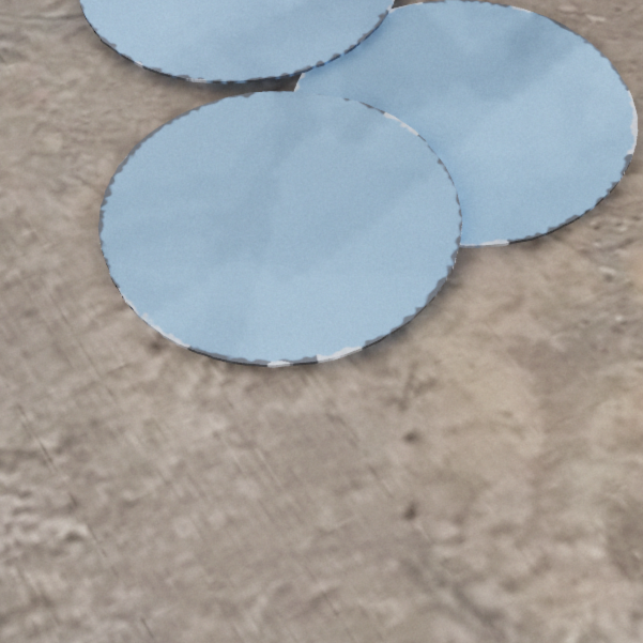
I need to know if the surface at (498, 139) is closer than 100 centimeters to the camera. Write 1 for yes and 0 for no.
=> 1
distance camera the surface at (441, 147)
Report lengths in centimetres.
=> 67.8 centimeters.
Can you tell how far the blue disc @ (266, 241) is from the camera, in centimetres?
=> 65.0 centimeters.
